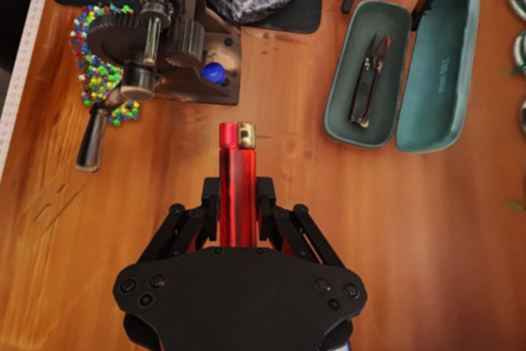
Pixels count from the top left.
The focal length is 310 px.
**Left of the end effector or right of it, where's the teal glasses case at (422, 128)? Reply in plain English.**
Should be right.

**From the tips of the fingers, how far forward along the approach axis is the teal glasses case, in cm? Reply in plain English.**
11.4 cm.

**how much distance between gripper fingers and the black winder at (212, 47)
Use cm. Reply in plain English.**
It measures 19.6 cm.

